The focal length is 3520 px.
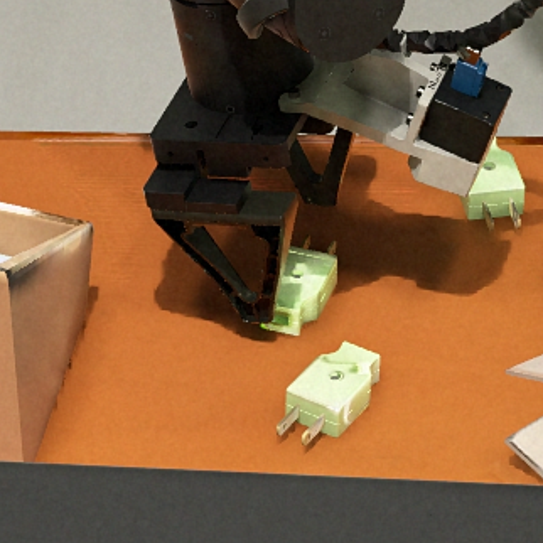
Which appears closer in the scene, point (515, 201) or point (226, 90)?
point (226, 90)

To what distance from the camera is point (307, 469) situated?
4.971 feet

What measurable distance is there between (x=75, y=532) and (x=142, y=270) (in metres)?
0.971

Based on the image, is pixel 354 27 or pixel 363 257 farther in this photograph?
pixel 363 257

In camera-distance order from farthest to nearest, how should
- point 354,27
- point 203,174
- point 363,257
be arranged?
point 363,257, point 203,174, point 354,27

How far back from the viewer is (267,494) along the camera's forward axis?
2.176 ft

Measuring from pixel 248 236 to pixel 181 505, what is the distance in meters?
0.986

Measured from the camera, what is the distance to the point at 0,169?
1685 millimetres

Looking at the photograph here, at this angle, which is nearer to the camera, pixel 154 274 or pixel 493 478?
pixel 493 478

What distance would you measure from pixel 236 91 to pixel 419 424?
0.166 metres

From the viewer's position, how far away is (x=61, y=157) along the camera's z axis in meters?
1.693

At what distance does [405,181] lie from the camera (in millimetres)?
1681

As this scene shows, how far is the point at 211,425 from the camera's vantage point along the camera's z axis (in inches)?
60.53

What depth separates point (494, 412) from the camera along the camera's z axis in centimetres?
154.7

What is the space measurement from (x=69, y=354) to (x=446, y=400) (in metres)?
0.169

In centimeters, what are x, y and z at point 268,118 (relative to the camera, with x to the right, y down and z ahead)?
(-0.1, -6.6, 152.0)

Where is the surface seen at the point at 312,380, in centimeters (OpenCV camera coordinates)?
(1.8, 4.8, 153.7)

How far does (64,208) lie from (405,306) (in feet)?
0.573

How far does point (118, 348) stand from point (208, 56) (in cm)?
14.9

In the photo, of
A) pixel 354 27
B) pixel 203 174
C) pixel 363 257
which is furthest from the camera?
pixel 363 257

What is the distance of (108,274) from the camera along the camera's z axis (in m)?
1.622

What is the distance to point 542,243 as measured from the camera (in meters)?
1.643

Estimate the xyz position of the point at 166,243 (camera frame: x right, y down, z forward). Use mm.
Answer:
(-49, -13, 1640)
